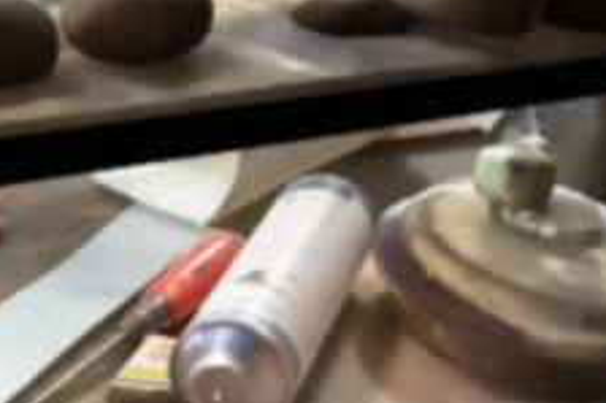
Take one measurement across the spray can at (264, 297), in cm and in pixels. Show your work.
True size ≈ 6.4 cm
Opposite edges: (221, 275), (326, 330)
Apparent size = √((326 - 221)² + (330 - 275)²) = 119 px
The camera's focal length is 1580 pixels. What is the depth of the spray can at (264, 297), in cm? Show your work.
Depth = focal length · true size / apparent size = 1580 · 6.4 / 119 = 85.0 cm
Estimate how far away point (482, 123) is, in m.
1.075
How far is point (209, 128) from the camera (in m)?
0.618
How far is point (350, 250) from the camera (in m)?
0.917
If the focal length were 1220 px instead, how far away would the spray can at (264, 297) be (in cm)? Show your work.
Depth = focal length · true size / apparent size = 1220 · 6.4 / 119 = 65.6 cm
